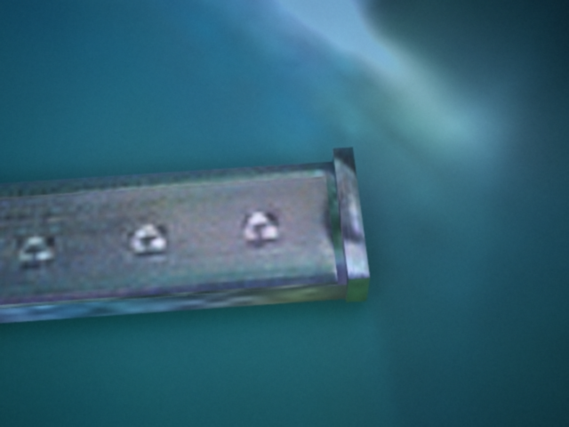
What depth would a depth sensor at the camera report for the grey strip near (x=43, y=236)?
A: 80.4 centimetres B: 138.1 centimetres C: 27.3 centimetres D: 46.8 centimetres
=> C
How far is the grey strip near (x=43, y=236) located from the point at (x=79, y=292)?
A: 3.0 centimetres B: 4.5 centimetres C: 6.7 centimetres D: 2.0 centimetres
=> D
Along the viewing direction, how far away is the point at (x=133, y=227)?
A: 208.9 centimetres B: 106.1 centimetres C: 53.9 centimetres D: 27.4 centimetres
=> D
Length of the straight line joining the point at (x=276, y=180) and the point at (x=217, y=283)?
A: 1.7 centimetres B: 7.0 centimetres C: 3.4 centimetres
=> C
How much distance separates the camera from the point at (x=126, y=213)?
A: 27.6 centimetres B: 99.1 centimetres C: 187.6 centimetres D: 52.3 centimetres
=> A
